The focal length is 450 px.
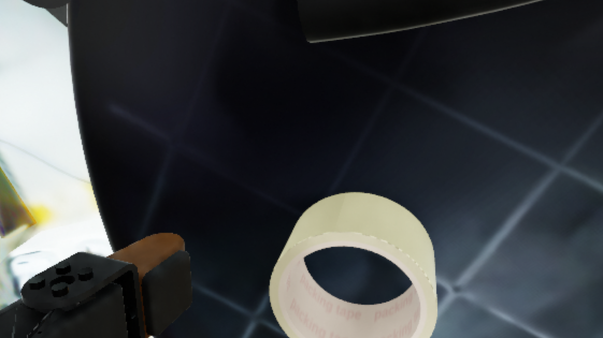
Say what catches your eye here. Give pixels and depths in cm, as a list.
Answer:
- yellowish tape roll [318,325]: 28.3 cm

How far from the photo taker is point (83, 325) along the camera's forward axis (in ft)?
0.39

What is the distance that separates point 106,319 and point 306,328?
168mm

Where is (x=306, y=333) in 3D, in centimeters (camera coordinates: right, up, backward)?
(0.3, -9.8, -27.3)

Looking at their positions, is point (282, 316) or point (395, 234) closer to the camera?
point (395, 234)

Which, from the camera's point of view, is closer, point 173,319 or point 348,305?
point 173,319

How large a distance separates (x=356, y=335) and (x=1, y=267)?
1250mm

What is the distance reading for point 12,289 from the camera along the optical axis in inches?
48.59

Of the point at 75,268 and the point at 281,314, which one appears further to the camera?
the point at 281,314

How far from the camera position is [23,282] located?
1212 millimetres

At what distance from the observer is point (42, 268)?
3.843ft

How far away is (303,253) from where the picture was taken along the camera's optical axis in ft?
0.81

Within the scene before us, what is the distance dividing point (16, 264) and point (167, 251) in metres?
1.27

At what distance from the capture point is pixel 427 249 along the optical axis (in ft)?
0.85

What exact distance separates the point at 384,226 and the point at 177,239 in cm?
12.1

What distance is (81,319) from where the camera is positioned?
118mm

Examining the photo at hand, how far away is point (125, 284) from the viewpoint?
0.454 ft

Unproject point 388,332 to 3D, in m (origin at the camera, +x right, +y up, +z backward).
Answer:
(0.053, -0.099, -0.276)
